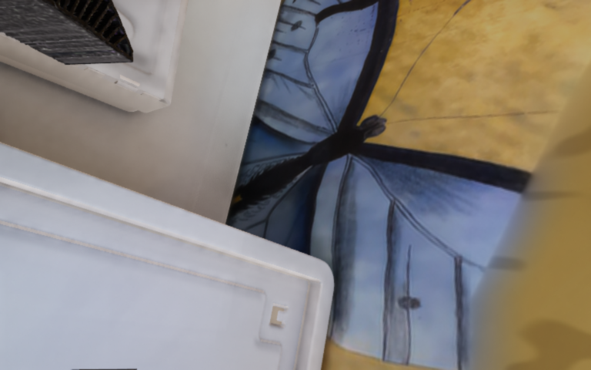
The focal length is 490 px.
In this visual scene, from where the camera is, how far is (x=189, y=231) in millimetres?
393

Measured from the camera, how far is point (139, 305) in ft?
1.227

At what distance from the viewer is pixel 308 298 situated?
1.676 feet

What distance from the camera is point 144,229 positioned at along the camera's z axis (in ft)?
1.259

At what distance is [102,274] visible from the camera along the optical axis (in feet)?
1.165

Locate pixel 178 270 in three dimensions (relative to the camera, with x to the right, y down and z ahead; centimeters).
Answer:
(-9.6, 7.0, 40.0)

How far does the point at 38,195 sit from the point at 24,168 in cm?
2.8

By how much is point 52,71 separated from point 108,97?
63mm

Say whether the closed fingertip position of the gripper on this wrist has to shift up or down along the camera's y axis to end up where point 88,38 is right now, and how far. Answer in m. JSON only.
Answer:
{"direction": "up", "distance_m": 0.056}

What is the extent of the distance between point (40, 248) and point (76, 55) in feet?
0.671

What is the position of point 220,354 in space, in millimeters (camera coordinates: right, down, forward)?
(-65, 147, 425)

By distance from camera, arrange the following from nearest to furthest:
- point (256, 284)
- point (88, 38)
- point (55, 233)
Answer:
1. point (88, 38)
2. point (55, 233)
3. point (256, 284)

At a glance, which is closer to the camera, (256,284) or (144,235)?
(144,235)

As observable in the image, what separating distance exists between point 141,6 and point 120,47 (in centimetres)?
37.9

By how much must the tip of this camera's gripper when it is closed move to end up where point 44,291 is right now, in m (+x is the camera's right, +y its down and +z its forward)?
(-0.101, 0.060, 0.130)

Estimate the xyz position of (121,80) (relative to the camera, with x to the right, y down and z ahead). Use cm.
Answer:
(-17.0, -10.2, 48.0)

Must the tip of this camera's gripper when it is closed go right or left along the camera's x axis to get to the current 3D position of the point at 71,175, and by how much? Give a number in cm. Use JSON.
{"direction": "left", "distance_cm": 8.5}

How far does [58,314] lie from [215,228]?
0.133m

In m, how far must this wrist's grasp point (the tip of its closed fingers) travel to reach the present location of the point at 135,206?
0.173

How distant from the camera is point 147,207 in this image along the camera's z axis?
367 millimetres

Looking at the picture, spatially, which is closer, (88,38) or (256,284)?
(88,38)

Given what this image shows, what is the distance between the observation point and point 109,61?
17.3 centimetres

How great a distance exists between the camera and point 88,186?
1.103ft

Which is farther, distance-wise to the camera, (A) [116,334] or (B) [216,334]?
(B) [216,334]

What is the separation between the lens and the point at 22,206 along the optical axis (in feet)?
1.058

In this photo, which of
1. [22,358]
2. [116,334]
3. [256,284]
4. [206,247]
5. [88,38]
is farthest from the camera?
[256,284]

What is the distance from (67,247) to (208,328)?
14.0 cm
